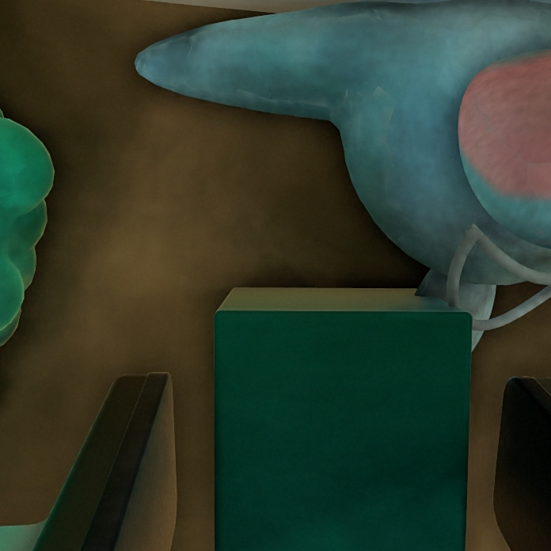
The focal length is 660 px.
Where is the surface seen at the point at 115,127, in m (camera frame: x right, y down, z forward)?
(-0.025, -0.023, 0.104)

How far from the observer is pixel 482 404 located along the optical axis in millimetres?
105

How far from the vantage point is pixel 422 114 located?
7.3cm

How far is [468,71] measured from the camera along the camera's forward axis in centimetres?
7.1

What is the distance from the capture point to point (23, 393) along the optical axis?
10.6cm

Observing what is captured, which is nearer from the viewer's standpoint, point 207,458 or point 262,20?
point 262,20

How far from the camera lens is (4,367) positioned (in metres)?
0.11

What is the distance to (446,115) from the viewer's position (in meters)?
0.07

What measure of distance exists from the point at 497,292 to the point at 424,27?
4.6 cm

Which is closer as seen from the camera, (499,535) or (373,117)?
(373,117)

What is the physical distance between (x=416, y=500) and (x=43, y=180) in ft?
0.20

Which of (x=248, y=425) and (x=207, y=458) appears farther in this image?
(x=207, y=458)

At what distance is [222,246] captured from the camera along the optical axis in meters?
0.11

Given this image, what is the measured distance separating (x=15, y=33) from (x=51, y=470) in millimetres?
68

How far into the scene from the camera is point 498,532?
0.11 meters

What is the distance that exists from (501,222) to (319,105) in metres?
0.04

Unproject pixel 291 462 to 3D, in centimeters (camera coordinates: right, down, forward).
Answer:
(0.2, 2.1, 7.6)
